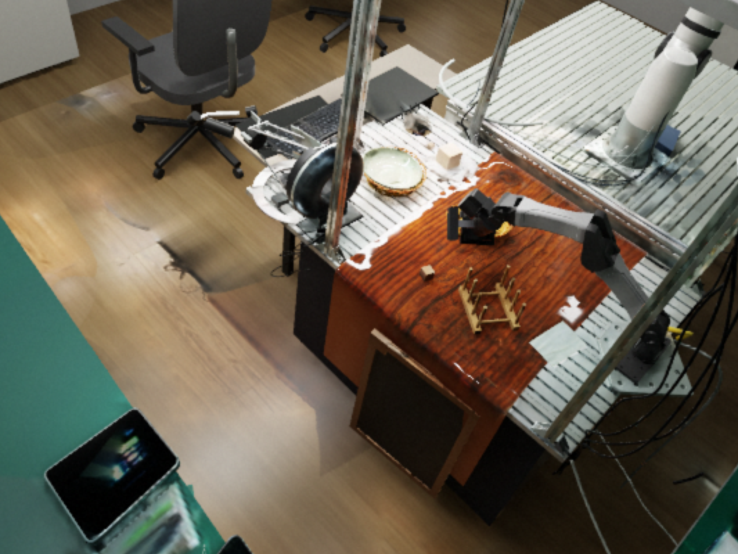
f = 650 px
what depth is the wooden dish rack at 463,294 at
Give it in feet. About 6.0 ft.
what depth is the pale green dish at 407,175 at
Give it in feet. About 7.0 ft.
what depth is the surface at 157,75 at
Give it in feet. About 9.1 ft.
what depth is the laptop at 393,97 at
Give it in feet. About 7.9 ft.
what depth is the surface at 573,162 at
Give it in feet. About 7.2 ft.
what depth is the surface at 227,36 at
Give it in feet. About 8.4 ft.
